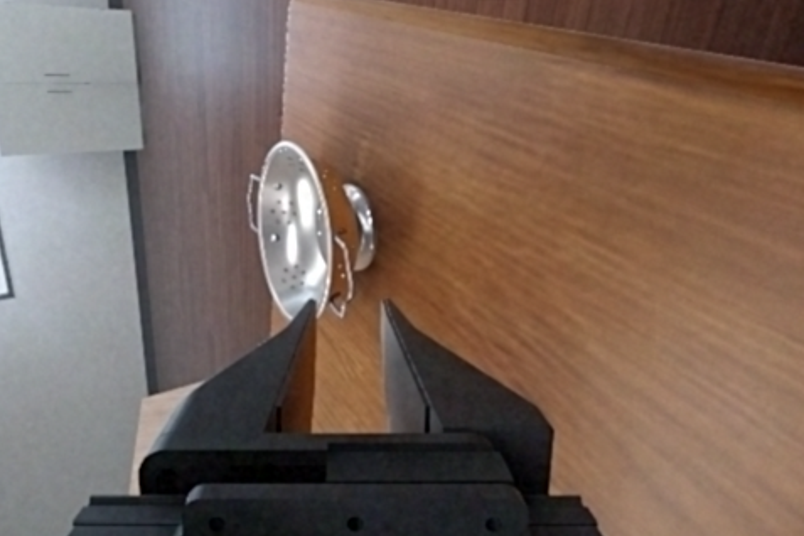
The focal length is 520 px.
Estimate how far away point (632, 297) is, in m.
0.159
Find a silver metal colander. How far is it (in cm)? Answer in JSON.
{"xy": [336, 216], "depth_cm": 23.9}
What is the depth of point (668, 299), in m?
0.150
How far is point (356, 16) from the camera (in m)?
0.259
